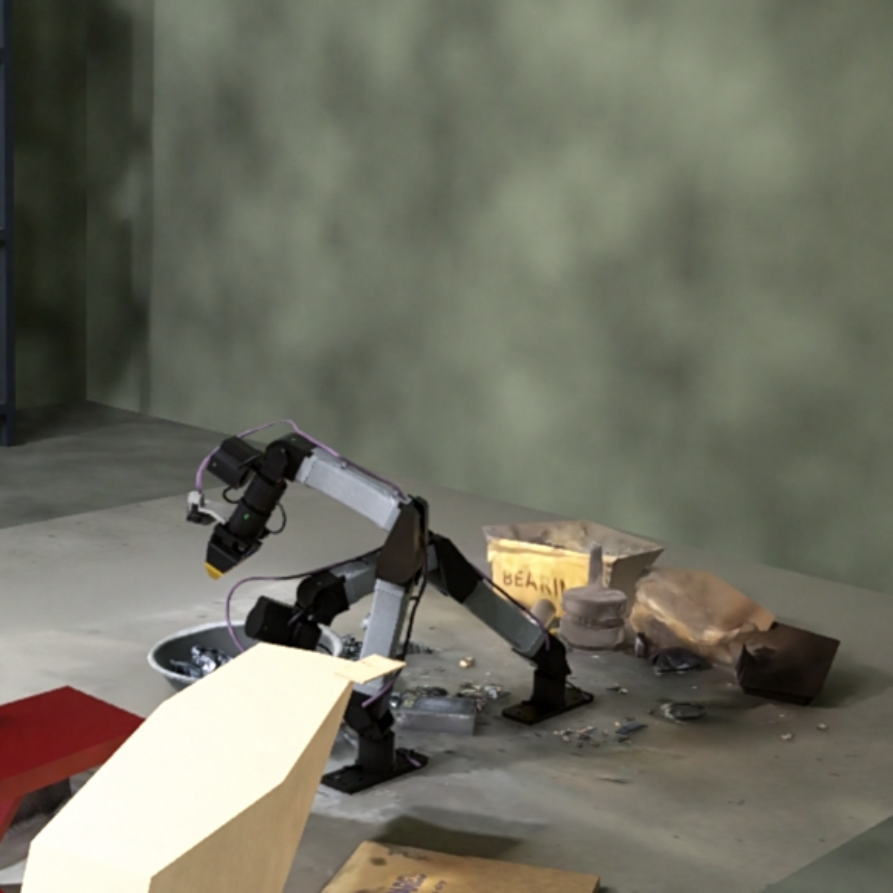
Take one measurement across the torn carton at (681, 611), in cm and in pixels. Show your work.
Physical size ≈ 28.8 cm
Opposite edges: (634, 602), (768, 628)
Apparent size = √((768 − 634)² + (628 − 602)²) = 136 px
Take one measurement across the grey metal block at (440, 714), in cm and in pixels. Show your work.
Physical size ≈ 13.7 cm
Opposite edges: (398, 712), (475, 716)
Apparent size = √((475 − 398)² + (716 − 712)²) = 77 px
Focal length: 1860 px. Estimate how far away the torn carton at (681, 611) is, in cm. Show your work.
Depth = focal length × physical size ÷ apparent size = 1860 × 28.8 ÷ 136 = 393.9 cm
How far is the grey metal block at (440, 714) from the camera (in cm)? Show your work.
Depth = focal length × physical size ÷ apparent size = 1860 × 13.7 ÷ 77 = 330.9 cm
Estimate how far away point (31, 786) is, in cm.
237.3
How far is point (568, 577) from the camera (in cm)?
393.9
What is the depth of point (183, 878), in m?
2.10
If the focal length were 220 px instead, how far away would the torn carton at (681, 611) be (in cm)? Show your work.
Depth = focal length × physical size ÷ apparent size = 220 × 28.8 ÷ 136 = 46.6 cm
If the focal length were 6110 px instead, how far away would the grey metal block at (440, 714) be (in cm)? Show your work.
Depth = focal length × physical size ÷ apparent size = 6110 × 13.7 ÷ 77 = 1087.1 cm
